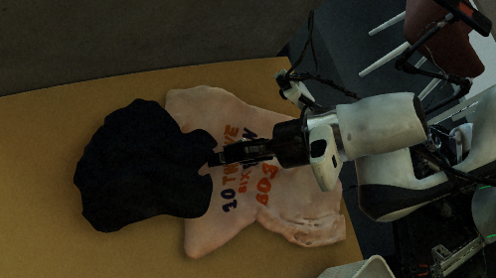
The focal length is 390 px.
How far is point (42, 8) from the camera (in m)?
0.52
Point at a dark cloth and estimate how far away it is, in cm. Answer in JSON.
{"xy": [120, 183], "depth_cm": 60.0}
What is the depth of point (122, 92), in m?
0.78
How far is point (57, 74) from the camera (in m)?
0.71
